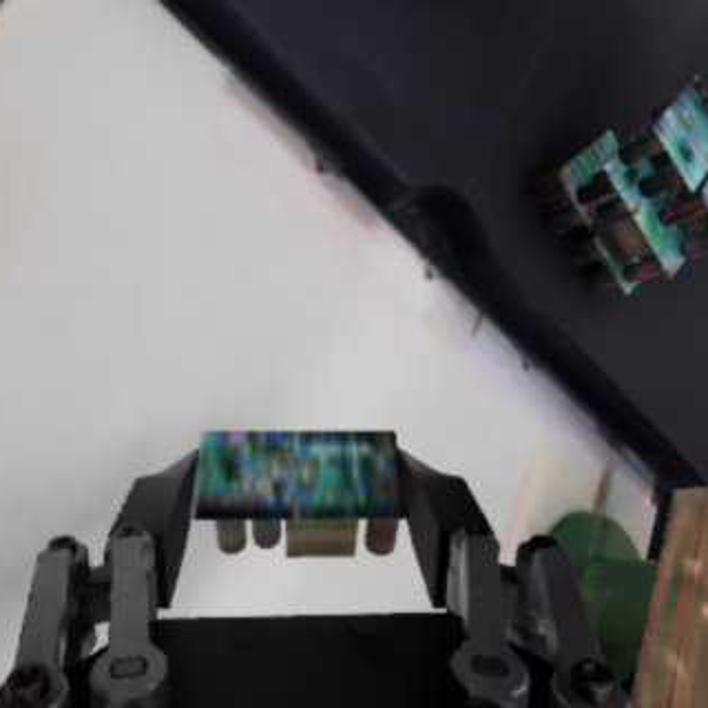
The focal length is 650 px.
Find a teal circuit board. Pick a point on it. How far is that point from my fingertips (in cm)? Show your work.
Where the fingertips would meet: pixel (297, 455), depth ≈ 20.5 cm
Teal circuit board: pixel (359, 481), depth ≈ 18.9 cm
Forward = object depth - fingertip depth = 18.9 - 20.5 = -1.6 cm
Right of the fingertips ≈ 1.8 cm
Down from the fingertips ≈ 0.5 cm
Total distance = √(forward² + right² + down²) = √((-1.6)² + 1.8² + 0.5²) = 2.5 cm
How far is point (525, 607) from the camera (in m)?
0.13
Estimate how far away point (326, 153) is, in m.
0.31
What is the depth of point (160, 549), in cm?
14.4
